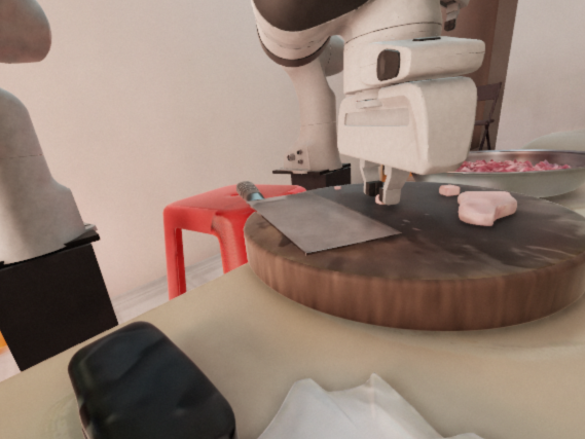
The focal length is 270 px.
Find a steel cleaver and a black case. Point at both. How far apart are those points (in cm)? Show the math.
Steel cleaver: at (328, 218), depth ~ 29.7 cm
Black case: at (149, 427), depth ~ 11.1 cm
Offset across the image ~ 14.9 cm
Depth offset = 29.7 - 11.1 = 18.6 cm
Distance = sqrt(offset across the image**2 + depth offset**2) = sqrt(14.9**2 + 18.6**2) = 23.8 cm
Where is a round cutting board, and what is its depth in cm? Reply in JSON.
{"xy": [348, 282], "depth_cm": 18.7}
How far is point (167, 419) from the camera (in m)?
0.112
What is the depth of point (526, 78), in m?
1.512
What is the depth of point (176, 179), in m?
1.279
